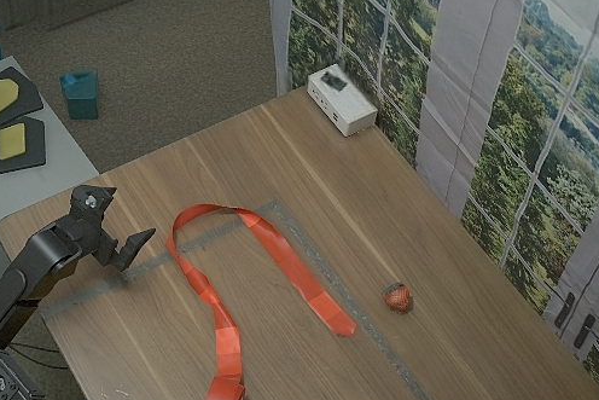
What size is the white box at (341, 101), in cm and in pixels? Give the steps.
Physical span ≈ 14.7 cm
Edges: (317, 72), (365, 128)
Apparent span = √((365 - 317)² + (128 - 72)²) = 74 px
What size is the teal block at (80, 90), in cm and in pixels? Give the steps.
Physical span ≈ 15.8 cm
Edges: (77, 67), (84, 119)
Apparent span = √((84 - 77)² + (119 - 67)²) = 52 px
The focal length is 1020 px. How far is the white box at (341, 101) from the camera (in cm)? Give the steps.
Distance = focal length · physical span / apparent span = 1020 · 14.7 / 74 = 202.6 cm
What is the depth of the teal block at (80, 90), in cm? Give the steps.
Distance = focal length · physical span / apparent span = 1020 · 15.8 / 52 = 309.9 cm
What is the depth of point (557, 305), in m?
1.709
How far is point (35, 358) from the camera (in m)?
2.618
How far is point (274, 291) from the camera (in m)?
1.778
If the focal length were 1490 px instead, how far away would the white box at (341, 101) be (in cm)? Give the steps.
Distance = focal length · physical span / apparent span = 1490 · 14.7 / 74 = 296.0 cm
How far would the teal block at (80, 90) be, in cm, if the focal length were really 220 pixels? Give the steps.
Distance = focal length · physical span / apparent span = 220 · 15.8 / 52 = 66.8 cm
